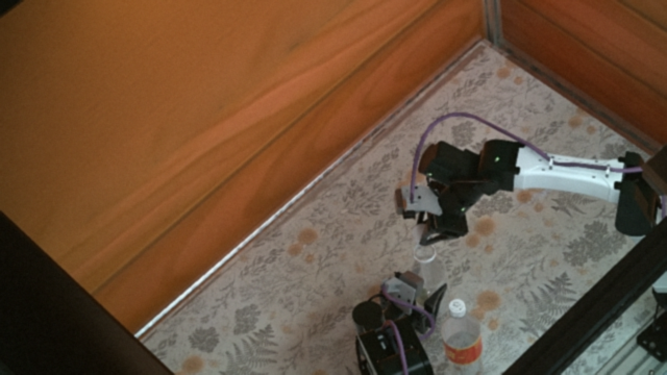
Q: Can you tell how far the clear bottle seen at <466, 342> is from the camera (meters)?
A: approx. 2.97 meters
Q: Give me the range from the camera to the spot at <274, 219>. I need it in meters.
A: approx. 3.43 meters
Q: what is distance of the spot at <595, 89> to the camera
I need it in meters.
A: approx. 3.50 meters
Q: Is the spot at <411, 359> out past 5 meters from the camera?
A: no
